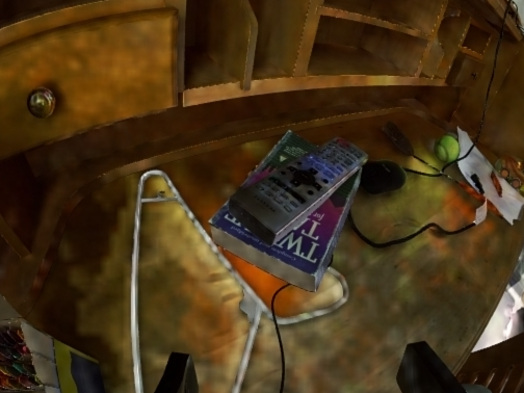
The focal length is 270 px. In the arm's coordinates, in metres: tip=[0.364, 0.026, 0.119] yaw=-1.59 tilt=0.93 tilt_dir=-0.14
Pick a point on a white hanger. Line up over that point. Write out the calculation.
White hanger: pixel (251, 297)
Where the gripper would land: (257, 383)
Error right in the image ≈ -0.009 m
Error up in the image ≈ 0.088 m
Image right, in the arm's axes = (cos(yaw), sin(yaw)) = (cos(-1.59), sin(-1.59)) = (-0.019, -1.000)
Image up, in the arm's axes = (-sin(yaw), cos(yaw)) = (1.000, -0.019)
Move = error right * image right + error up * image up = -0.009 * (-0.019, -1.000) + 0.088 * (1.000, -0.019) = (0.088, 0.007) m
Goal = tip + move = (0.364, 0.026) + (0.088, 0.007) = (0.452, 0.033) m
Length of the move = sqrt(0.088^2 + 0.007^2) = 0.088 m
Lined up already (within 0.02 m)? 0.088 >= 0.02, so no
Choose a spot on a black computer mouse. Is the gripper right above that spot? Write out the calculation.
Black computer mouse: pixel (389, 176)
Where the gripper would land: (257, 383)
Error right in the image ≈ 0.198 m
Error up in the image ≈ 0.284 m
Image right, in the arm's axes = (cos(yaw), sin(yaw)) = (cos(-1.59), sin(-1.59)) = (-0.019, -1.000)
Image up, in the arm's axes = (-sin(yaw), cos(yaw)) = (1.000, -0.019)
Move = error right * image right + error up * image up = 0.198 * (-0.019, -1.000) + 0.284 * (1.000, -0.019) = (0.280, -0.203) m
Goal = tip + move = (0.364, 0.026) + (0.280, -0.203) = (0.644, -0.177) m
Length of the move = sqrt(0.280^2 + (-0.203)^2) = 0.346 m
Lined up (within 0.02 m)? 0.346 >= 0.02, so no
